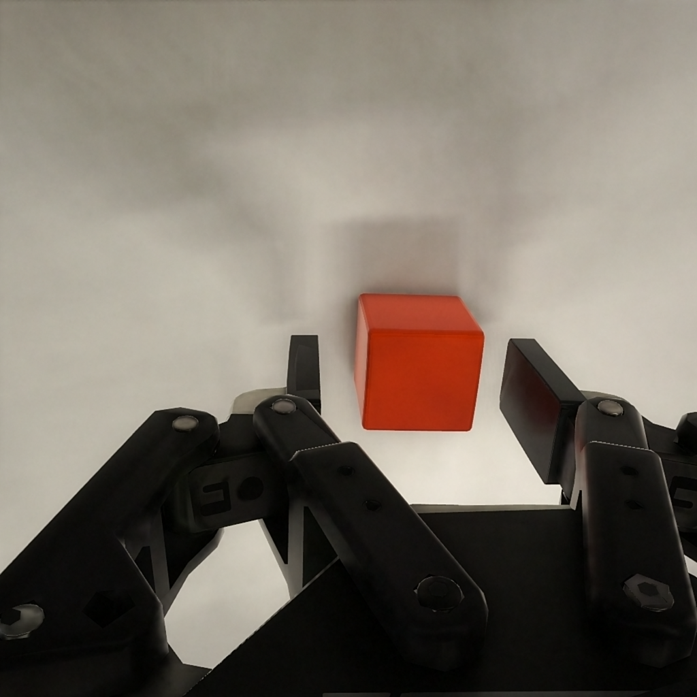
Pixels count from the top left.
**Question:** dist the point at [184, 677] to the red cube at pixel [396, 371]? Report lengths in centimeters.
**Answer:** 9.6 centimeters

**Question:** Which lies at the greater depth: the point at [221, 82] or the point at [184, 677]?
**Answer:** The point at [221, 82]

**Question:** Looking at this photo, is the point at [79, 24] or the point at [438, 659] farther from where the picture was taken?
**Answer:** The point at [79, 24]

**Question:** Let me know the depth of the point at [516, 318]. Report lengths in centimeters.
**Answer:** 19.1 centimeters

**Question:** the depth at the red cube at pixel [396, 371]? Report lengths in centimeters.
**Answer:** 16.2 centimeters

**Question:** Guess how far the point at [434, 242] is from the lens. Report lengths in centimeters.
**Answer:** 18.0 centimeters

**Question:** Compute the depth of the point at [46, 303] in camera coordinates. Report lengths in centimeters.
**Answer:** 18.0 centimeters

